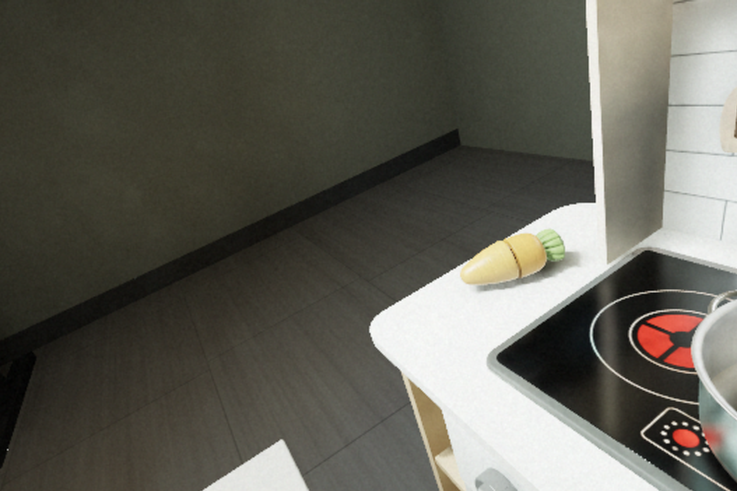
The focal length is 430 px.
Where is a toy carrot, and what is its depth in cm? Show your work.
Location: (488, 260)
Opposite edges: (462, 281), (512, 256)
Span in the image = sqrt((512 - 462)^2 + (281 - 256)^2) = 56 px
Physical span ≈ 4.8 cm
Depth = focal length * physical span / span in the image = 430 * 4.8 / 56 = 36.9 cm
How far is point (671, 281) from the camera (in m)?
0.330
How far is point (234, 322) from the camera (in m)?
1.574
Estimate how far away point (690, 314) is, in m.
0.299
